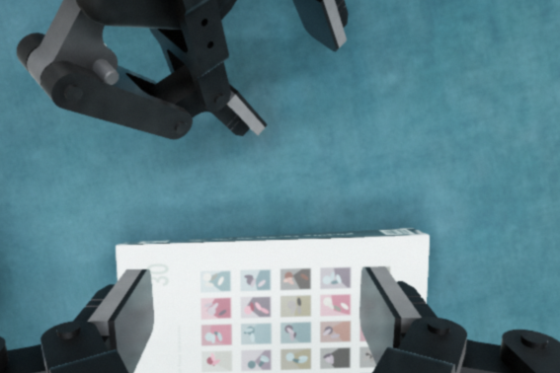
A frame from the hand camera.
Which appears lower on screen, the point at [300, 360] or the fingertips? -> the point at [300, 360]
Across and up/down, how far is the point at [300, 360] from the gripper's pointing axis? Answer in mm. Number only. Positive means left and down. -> -21, 64
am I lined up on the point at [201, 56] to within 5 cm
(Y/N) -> N
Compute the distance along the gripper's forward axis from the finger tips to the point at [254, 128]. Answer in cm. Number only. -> 7.4
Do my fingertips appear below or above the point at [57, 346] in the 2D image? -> above
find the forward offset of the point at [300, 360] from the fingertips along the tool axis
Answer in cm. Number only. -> 6.2
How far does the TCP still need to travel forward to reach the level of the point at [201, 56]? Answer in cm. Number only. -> 2.0
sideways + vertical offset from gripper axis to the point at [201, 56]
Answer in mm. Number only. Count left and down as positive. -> 18, -76
